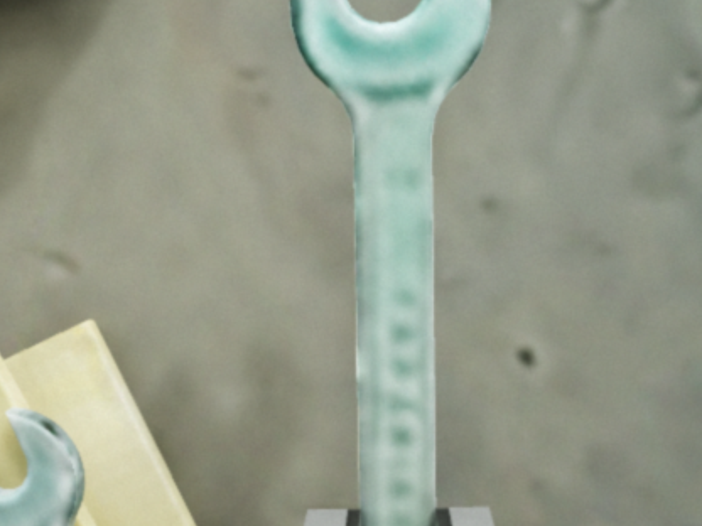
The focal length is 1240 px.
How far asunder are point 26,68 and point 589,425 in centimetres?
11.7

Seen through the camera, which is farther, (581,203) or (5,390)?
(581,203)

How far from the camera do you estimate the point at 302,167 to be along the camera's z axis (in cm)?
21.6

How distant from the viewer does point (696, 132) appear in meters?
0.21

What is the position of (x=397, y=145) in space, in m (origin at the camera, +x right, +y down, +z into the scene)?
(0.006, -0.014, 0.151)

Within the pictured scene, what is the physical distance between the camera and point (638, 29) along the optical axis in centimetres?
20.6

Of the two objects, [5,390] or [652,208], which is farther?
[652,208]

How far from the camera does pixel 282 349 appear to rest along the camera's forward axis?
0.723 feet

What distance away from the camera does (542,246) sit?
0.21 meters

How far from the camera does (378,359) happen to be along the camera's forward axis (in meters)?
0.15

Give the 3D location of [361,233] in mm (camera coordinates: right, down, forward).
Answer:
(1, -4, 152)

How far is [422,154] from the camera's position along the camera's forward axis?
0.494 feet

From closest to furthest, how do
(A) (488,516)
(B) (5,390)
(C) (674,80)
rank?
(A) (488,516) → (B) (5,390) → (C) (674,80)

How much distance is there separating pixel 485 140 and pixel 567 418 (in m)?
0.05

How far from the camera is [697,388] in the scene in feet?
0.69

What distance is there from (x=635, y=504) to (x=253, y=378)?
7.1 centimetres

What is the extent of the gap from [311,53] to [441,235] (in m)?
0.07
